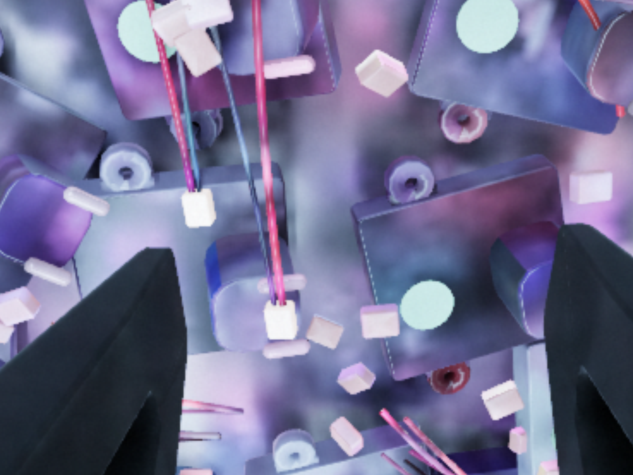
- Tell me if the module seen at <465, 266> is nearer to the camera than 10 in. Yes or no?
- Yes.
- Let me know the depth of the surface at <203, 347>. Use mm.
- 170 mm.
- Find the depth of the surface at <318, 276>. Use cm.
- Somewhere near 18.5 cm.
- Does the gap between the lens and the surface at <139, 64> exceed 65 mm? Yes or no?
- Yes.
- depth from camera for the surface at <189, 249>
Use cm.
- I'd say 15.9 cm.
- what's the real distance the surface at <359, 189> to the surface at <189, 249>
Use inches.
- I get 1.4 in.
